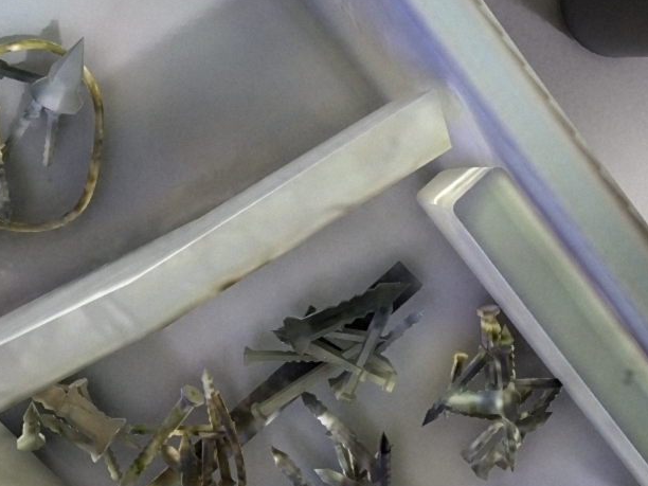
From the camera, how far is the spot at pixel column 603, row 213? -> ~127 millimetres.
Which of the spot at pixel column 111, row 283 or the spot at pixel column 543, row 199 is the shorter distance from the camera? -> The spot at pixel column 543, row 199.
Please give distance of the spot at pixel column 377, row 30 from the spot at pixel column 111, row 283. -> ~70 millimetres.
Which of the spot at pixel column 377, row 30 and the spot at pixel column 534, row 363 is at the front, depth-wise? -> The spot at pixel column 377, row 30.
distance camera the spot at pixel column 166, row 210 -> ~193 millimetres.
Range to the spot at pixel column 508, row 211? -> ~140 millimetres.
